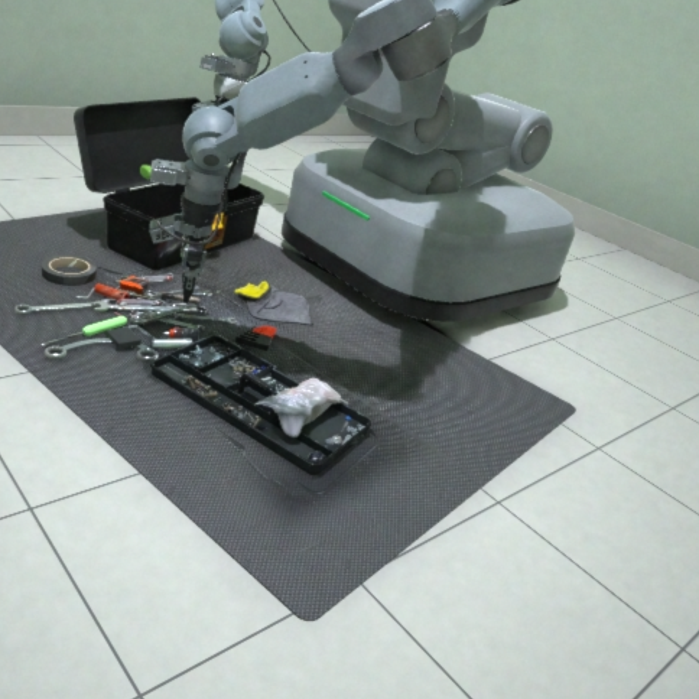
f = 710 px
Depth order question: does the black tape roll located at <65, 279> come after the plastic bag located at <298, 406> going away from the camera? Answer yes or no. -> Yes
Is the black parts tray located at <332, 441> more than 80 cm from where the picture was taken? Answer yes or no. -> Yes
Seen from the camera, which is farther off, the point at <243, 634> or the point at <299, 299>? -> The point at <299, 299>
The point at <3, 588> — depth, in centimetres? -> 78.9 cm
